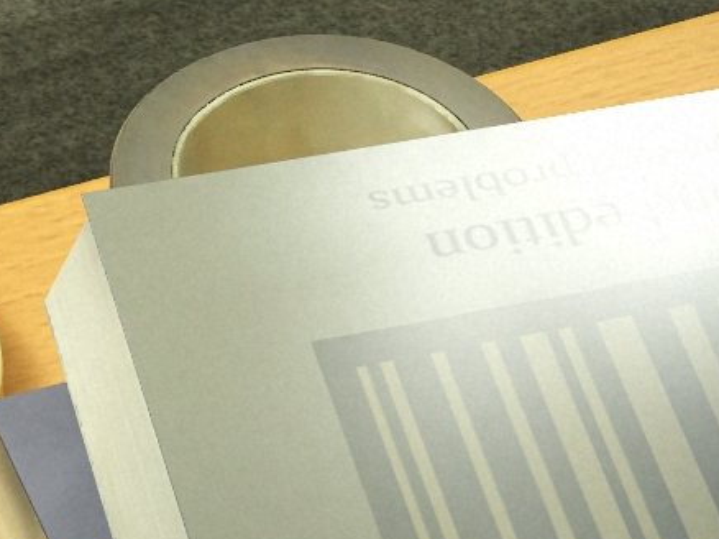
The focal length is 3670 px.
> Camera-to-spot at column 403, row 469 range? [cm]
60.0
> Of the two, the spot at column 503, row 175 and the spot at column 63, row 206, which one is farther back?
spot at column 63, row 206
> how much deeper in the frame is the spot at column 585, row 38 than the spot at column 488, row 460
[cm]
196.7
